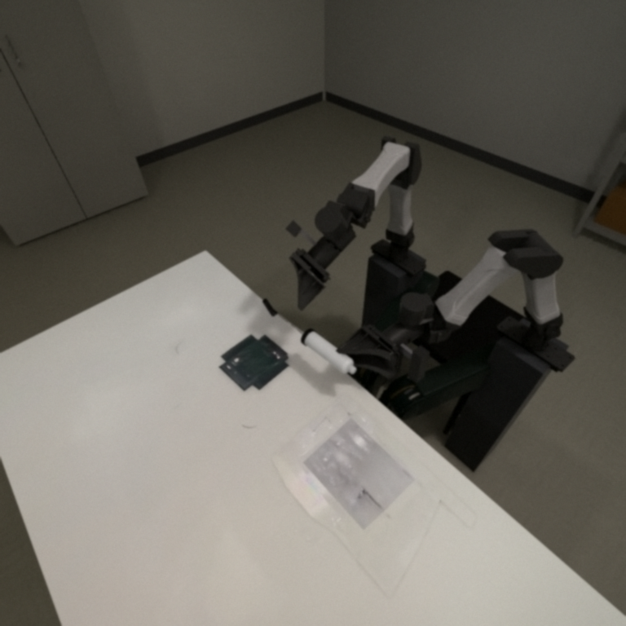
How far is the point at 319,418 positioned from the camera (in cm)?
90.9

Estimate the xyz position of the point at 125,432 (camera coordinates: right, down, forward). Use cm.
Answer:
(-41.9, 26.7, 89.8)

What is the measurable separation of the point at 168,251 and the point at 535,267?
2.21 m

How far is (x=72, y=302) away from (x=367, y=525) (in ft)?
6.93

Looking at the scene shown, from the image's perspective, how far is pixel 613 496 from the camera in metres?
1.49

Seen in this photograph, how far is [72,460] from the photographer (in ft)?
2.81

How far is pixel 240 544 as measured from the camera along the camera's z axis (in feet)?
2.44

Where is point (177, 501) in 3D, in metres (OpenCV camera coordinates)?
(-0.269, 0.374, 0.796)

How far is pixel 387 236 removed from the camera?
1.28m

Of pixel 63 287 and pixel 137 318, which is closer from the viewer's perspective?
pixel 137 318

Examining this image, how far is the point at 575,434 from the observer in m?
1.65

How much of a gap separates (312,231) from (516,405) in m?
1.76

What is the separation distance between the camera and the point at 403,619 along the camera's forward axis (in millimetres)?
662

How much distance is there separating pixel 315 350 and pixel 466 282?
0.36 metres

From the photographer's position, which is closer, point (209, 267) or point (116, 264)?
point (209, 267)

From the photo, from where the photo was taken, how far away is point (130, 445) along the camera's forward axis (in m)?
0.88

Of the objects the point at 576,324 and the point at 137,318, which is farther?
the point at 576,324
